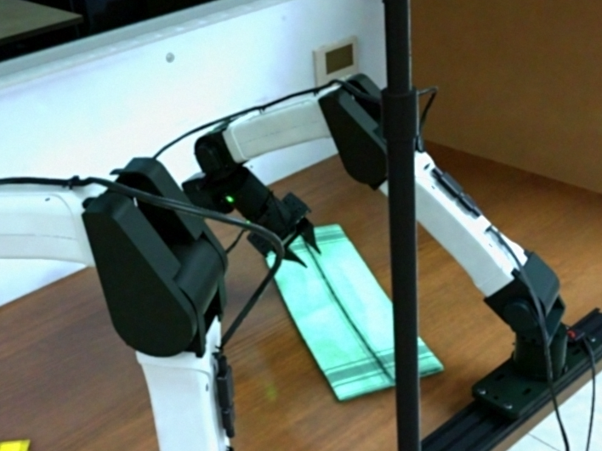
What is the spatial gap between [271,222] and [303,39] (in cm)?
58.8

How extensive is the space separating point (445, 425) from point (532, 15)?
843 millimetres

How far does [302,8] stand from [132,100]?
1.381 feet

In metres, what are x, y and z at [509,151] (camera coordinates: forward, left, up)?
(1.659, -0.430, 0.152)

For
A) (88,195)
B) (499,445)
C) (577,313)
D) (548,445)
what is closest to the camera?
(88,195)

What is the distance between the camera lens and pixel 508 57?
1.567 meters

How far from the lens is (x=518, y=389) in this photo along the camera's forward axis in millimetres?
1011

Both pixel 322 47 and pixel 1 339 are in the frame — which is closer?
pixel 1 339

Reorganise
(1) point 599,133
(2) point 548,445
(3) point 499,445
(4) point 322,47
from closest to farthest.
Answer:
(3) point 499,445 → (1) point 599,133 → (4) point 322,47 → (2) point 548,445

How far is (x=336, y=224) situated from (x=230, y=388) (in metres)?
0.891

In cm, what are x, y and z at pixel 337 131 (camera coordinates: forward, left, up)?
(98.3, -4.4, 11.7)

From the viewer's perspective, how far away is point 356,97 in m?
1.041

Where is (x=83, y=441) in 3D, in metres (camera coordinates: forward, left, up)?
(1.037, 0.292, -0.290)

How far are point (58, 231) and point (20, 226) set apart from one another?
0.107ft

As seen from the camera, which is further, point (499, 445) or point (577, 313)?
point (577, 313)

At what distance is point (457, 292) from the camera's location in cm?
128.0

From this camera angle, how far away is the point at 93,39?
4.441 ft

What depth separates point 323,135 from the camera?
1019mm

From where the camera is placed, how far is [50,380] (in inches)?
45.52

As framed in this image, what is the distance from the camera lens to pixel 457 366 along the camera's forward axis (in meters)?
1.121

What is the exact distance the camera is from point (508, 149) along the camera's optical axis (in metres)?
1.661

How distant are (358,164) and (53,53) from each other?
622 millimetres

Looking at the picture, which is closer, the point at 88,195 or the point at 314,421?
the point at 88,195
